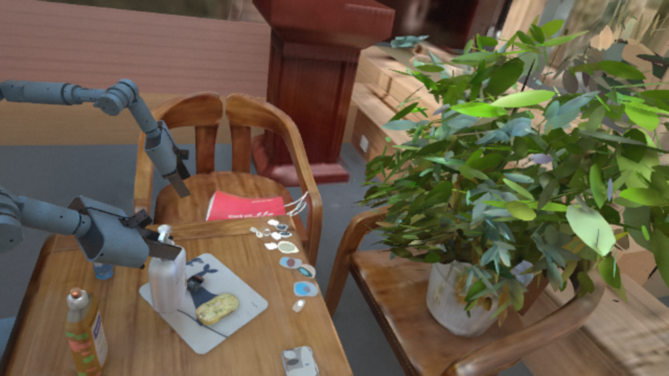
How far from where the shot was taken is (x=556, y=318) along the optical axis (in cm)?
106.8

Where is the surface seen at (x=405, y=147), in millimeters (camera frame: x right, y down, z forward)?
(189, -108, 1049)

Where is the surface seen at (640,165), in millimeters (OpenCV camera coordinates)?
(637, -47, 817)

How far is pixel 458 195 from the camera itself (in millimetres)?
1078

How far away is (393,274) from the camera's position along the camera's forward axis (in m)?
1.452

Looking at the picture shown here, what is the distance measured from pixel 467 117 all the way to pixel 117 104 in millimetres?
847

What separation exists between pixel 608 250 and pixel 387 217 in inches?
26.92

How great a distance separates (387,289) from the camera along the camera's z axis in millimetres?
1380

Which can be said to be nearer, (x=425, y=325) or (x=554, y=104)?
(x=554, y=104)

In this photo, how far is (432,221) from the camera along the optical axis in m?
1.016

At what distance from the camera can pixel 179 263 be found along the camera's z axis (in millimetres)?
798

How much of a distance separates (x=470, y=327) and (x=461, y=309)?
0.088 m

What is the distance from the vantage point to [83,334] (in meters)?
0.707

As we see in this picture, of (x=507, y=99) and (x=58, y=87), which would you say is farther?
(x=58, y=87)

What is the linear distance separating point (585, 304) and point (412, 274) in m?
0.557

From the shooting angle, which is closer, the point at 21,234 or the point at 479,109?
the point at 21,234

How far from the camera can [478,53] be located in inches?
43.14
